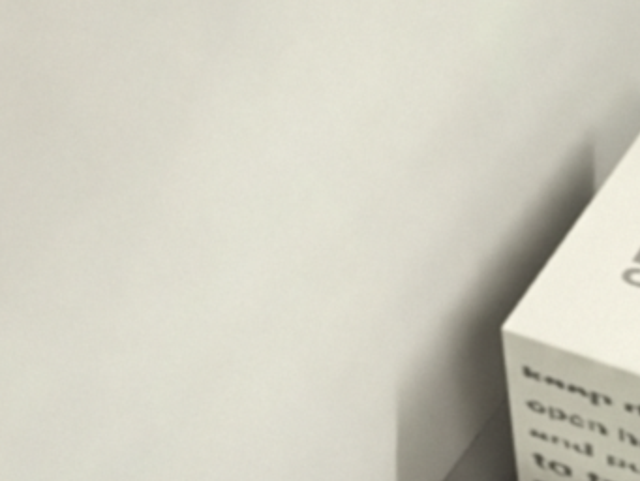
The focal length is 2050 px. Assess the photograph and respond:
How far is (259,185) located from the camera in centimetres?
38.5

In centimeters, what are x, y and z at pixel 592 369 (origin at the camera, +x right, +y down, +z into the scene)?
(5.6, 2.7, 42.2)

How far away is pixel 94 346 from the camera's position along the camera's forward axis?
1.167ft

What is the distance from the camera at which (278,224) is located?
0.395 m

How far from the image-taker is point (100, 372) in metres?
0.359

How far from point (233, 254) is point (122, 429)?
0.128ft

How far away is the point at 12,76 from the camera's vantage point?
0.316m

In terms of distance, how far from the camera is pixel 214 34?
35.7 cm

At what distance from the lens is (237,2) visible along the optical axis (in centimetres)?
36.0

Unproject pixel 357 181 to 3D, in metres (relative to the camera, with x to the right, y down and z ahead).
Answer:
(0.008, -0.012, 0.415)

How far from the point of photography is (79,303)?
0.348 m

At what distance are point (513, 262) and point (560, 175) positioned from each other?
0.026 metres

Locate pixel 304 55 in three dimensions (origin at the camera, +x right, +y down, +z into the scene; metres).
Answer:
(-0.003, -0.034, 0.384)

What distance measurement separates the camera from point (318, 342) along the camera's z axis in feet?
1.384
